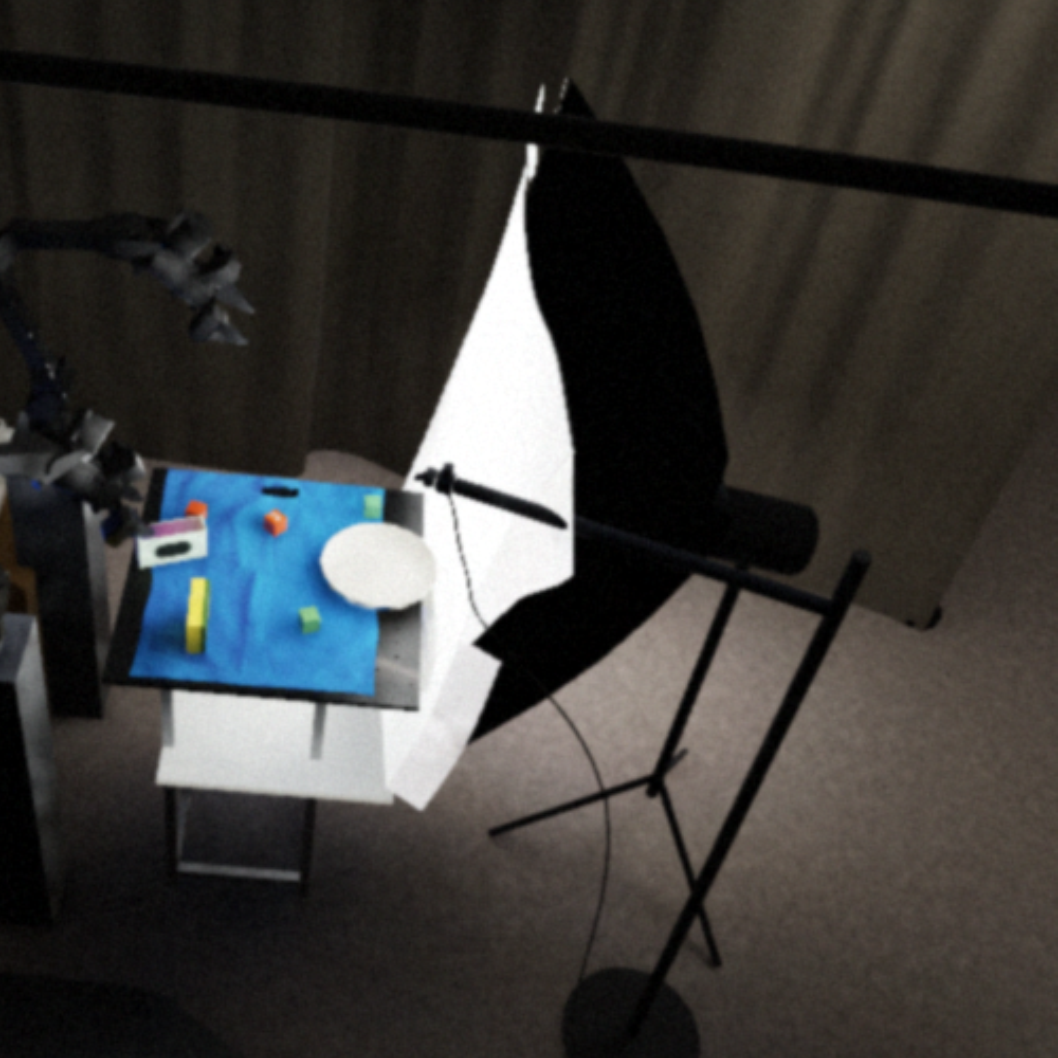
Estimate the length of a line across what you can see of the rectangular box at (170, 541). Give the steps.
Actual size ≈ 12.1 cm
Edges: (135, 547), (206, 535)
Size in pixels = √((206 − 135)² + (547 − 535)²) = 72 px
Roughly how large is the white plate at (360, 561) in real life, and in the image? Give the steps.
Actual size ≈ 20.0 cm
Edges: (321, 567), (438, 567)
Size in pixels = 438 − 321 = 117 px
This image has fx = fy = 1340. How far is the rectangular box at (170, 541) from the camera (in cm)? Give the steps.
Depth = focal length × actual size ÷ size in pixels = 1340 × 12.1 ÷ 72 = 225.2 cm
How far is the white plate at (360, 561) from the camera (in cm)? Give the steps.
Depth = focal length × actual size ÷ size in pixels = 1340 × 20.0 ÷ 117 = 229.1 cm
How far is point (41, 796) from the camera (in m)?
2.359
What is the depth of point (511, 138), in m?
0.876
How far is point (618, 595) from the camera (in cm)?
226.5
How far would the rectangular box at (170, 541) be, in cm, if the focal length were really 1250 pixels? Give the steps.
Depth = focal length × actual size ÷ size in pixels = 1250 × 12.1 ÷ 72 = 210.1 cm
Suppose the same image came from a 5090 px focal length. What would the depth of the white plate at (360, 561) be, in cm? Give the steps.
Depth = focal length × actual size ÷ size in pixels = 5090 × 20.0 ÷ 117 = 870.1 cm
